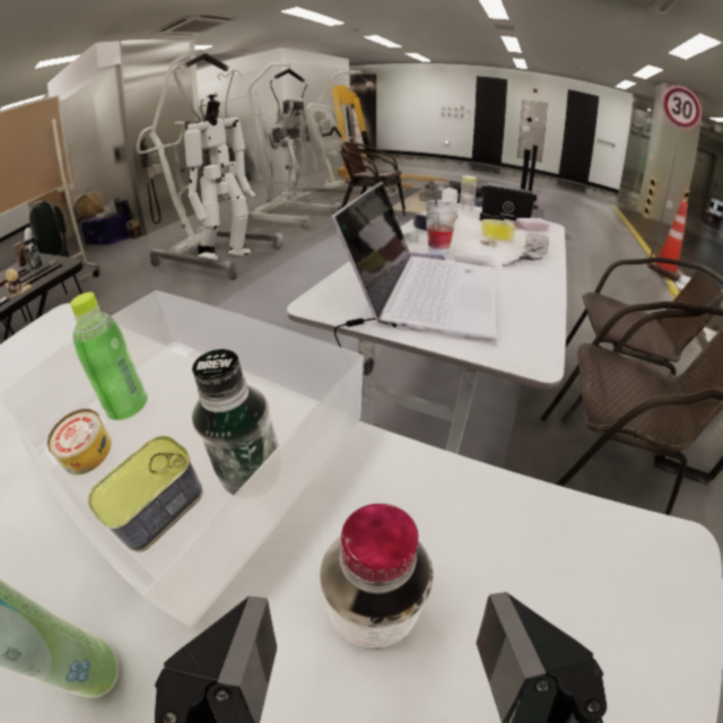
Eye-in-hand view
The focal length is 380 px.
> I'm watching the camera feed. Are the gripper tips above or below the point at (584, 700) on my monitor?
Above
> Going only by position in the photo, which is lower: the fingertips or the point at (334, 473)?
The fingertips
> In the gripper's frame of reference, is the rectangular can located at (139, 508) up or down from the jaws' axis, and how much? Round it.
Down by 2 inches
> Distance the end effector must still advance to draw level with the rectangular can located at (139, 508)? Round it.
5 inches
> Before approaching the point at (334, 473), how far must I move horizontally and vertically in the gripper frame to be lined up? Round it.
Left by 1 inch, then down by 2 inches
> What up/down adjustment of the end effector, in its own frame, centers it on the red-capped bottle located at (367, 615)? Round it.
Down by 2 inches
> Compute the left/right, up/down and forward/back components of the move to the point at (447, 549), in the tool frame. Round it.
Right by 3 inches, then down by 4 inches, then forward by 6 inches
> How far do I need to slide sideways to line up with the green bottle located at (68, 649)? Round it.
Left by 7 inches
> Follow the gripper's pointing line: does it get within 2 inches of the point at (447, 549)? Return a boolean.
False
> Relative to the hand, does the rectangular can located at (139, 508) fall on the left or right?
Left
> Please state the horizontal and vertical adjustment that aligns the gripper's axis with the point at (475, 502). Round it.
Right by 4 inches, then down by 3 inches
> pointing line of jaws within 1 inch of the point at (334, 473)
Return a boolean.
False
